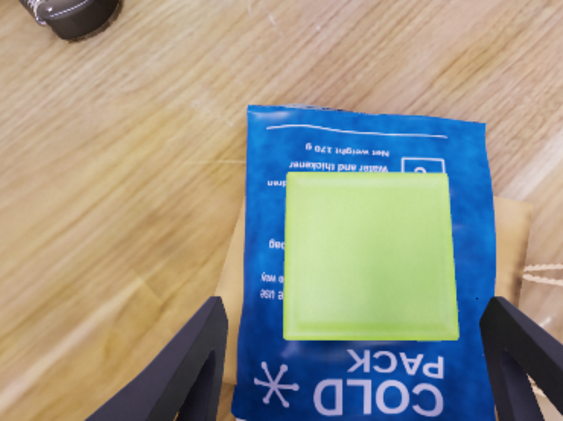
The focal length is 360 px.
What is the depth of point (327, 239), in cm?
11.6
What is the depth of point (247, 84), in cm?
20.8
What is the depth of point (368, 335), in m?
0.110
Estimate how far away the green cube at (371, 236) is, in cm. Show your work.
Actual span ≈ 5.4 cm
Edges: (371, 171), (371, 340)
Span in pixels = 340 - 171 = 169 px
Distance = focal length × actual span / span in pixels = 360 × 5.4 / 169 = 11.5 cm
